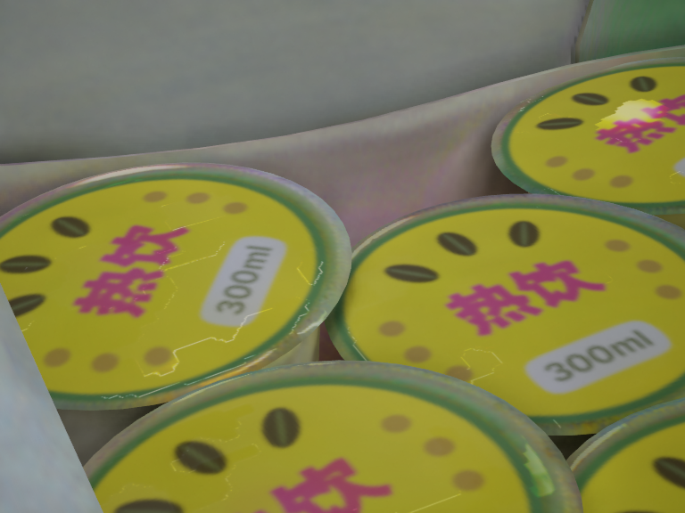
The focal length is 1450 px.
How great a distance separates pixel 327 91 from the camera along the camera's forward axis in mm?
412

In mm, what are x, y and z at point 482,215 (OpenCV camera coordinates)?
(33, -10, 347)

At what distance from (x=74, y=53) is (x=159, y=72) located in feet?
0.08

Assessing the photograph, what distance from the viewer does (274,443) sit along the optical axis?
0.27 meters

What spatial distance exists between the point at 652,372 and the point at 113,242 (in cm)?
12.3

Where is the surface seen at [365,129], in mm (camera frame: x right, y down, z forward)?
(6, -34, 394)

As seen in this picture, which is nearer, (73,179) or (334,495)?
(334,495)

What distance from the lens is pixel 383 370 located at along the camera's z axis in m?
0.28

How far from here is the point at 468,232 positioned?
34.0 centimetres

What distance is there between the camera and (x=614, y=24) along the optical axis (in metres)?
0.44

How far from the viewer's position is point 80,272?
12.61 inches

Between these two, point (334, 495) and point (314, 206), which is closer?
point (334, 495)

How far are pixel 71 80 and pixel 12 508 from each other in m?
0.27

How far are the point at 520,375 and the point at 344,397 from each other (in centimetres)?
3.8

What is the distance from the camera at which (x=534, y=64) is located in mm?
437

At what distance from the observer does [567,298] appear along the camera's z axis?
31.3cm

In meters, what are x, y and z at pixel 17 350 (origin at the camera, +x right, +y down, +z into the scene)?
(-0.032, 0.009, 0.145)

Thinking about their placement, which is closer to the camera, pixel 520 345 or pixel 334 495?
pixel 334 495

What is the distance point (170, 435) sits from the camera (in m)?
0.27

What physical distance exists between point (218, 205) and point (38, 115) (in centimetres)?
6.8

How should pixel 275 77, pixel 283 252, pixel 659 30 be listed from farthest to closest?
1. pixel 659 30
2. pixel 275 77
3. pixel 283 252

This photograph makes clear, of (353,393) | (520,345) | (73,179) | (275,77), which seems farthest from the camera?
(275,77)

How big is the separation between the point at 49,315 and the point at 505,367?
0.319 feet
